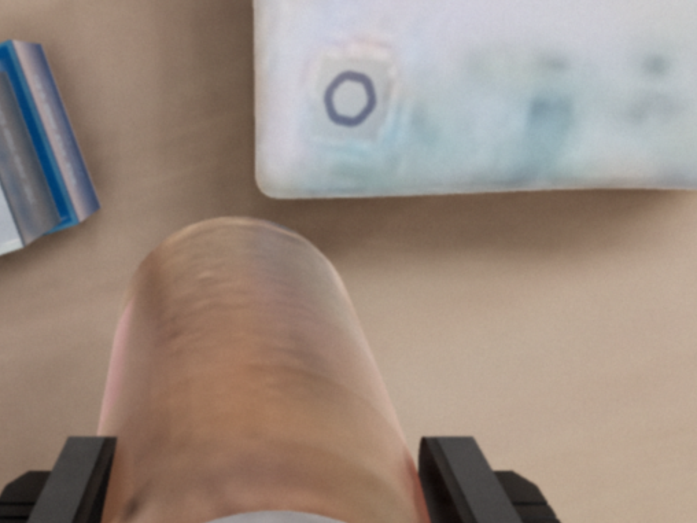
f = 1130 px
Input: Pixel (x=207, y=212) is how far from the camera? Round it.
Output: The camera is 36 centimeters from pixel (x=207, y=212).
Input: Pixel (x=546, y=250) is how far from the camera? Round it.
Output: The camera is 36 centimeters from pixel (x=546, y=250).
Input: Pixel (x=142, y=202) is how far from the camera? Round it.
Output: The camera is 35 centimeters from pixel (x=142, y=202).
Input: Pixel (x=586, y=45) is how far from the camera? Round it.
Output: The camera is 28 centimeters from pixel (x=586, y=45).
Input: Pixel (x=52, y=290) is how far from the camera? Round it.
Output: The camera is 36 centimeters from pixel (x=52, y=290).
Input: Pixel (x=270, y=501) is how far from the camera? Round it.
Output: The camera is 12 centimeters from pixel (x=270, y=501).
